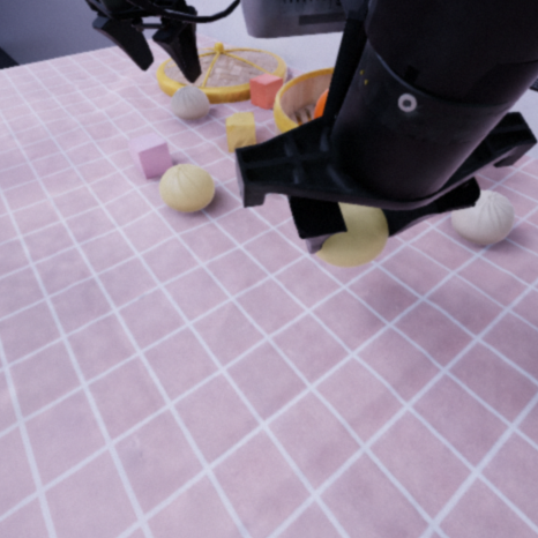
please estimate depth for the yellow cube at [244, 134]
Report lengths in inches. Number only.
16.6
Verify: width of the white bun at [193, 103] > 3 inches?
no
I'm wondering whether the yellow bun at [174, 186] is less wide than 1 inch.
no
